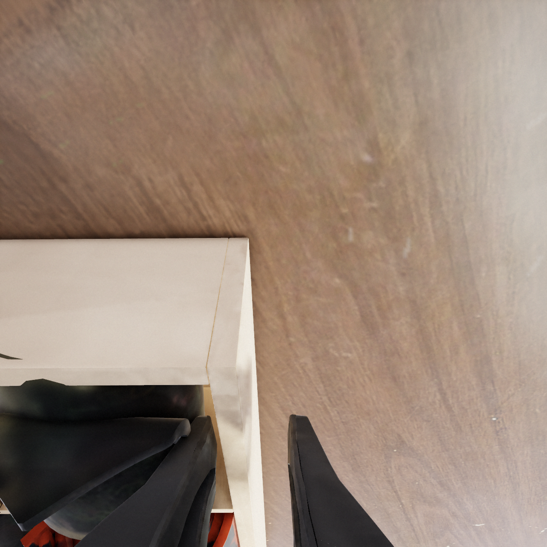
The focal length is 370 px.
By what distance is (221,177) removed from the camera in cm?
11.0

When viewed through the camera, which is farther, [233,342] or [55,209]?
[55,209]

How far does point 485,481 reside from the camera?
0.236 m

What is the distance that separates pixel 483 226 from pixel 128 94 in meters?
0.114

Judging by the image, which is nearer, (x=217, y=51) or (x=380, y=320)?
(x=217, y=51)

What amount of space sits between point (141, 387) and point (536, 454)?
0.772 ft

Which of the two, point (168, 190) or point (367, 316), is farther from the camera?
point (367, 316)

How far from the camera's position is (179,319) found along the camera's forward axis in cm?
9.3

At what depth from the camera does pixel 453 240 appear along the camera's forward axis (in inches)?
4.90

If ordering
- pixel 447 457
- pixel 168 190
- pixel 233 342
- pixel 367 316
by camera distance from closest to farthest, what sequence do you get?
pixel 233 342, pixel 168 190, pixel 367 316, pixel 447 457

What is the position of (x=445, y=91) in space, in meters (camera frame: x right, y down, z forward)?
(0.045, -0.047, 0.096)

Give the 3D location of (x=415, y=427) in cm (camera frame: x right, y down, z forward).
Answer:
(7.5, 8.2, 19.6)

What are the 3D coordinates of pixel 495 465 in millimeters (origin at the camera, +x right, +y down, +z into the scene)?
(134, 115, 223)

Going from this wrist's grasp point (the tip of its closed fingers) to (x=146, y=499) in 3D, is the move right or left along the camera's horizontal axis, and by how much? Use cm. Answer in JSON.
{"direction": "left", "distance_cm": 2.0}

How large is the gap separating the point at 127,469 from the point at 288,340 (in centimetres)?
7.5

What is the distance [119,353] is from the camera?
0.276ft

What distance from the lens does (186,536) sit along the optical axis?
0.323 feet

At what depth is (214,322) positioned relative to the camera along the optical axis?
0.092m

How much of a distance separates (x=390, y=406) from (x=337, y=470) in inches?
2.82

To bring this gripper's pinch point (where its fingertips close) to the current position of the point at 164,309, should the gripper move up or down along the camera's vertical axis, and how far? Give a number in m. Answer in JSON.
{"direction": "up", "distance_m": 0.042}

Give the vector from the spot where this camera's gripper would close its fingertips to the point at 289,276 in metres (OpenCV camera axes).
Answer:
(0.012, -0.050, 0.013)

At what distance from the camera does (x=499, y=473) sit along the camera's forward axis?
9.03 inches

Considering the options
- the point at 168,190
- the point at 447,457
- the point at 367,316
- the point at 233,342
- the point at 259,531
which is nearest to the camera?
the point at 233,342

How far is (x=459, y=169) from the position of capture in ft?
0.358

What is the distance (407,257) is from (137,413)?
0.320ft

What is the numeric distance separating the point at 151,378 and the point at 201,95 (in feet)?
0.236

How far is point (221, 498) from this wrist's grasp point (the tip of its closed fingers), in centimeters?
3.3
